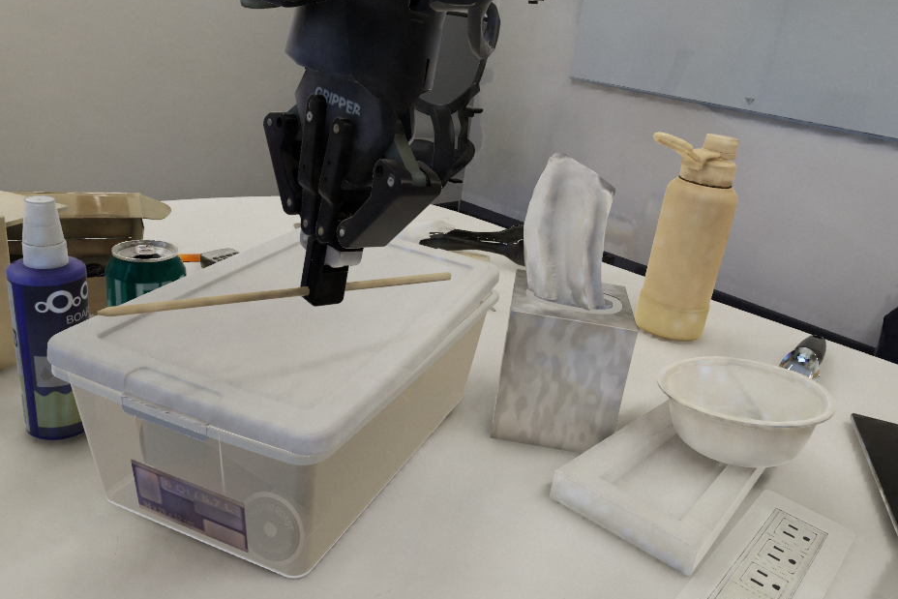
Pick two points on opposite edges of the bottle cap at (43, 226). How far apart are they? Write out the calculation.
Physical size ≈ 3.7 cm
Edges: (43, 195), (43, 246)
Apparent size = 246 − 195 = 51 px
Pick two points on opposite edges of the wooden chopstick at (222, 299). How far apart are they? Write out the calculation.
Physical size ≈ 10.7 cm
Edges: (96, 313), (309, 290)
Apparent size = √((309 − 96)² + (313 − 290)²) = 214 px
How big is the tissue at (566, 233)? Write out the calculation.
Physical size ≈ 12.6 cm
Edges: (560, 299), (574, 159)
Apparent size = √((574 − 560)² + (299 − 159)²) = 141 px
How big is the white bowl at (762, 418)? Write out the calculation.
Physical size ≈ 12.4 cm
Edges: (667, 396), (814, 428)
Apparent size = √((814 − 667)² + (428 − 396)²) = 150 px
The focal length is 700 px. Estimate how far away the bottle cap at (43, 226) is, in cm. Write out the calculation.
Distance from the camera = focal length × physical size / apparent size = 700 × 3.7 / 51 = 50.8 cm
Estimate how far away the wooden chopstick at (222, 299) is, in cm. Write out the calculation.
Distance from the camera = focal length × physical size / apparent size = 700 × 10.7 / 214 = 35.0 cm
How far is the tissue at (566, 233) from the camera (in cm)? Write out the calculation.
Distance from the camera = focal length × physical size / apparent size = 700 × 12.6 / 141 = 62.6 cm
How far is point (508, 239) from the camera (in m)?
1.19
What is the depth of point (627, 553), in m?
0.52
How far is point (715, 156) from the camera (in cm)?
84.9
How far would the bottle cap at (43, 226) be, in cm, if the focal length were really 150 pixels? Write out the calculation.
Distance from the camera = focal length × physical size / apparent size = 150 × 3.7 / 51 = 10.9 cm
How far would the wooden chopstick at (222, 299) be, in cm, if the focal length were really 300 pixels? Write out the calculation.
Distance from the camera = focal length × physical size / apparent size = 300 × 10.7 / 214 = 15.0 cm
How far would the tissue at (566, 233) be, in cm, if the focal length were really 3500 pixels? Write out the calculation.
Distance from the camera = focal length × physical size / apparent size = 3500 × 12.6 / 141 = 312.8 cm
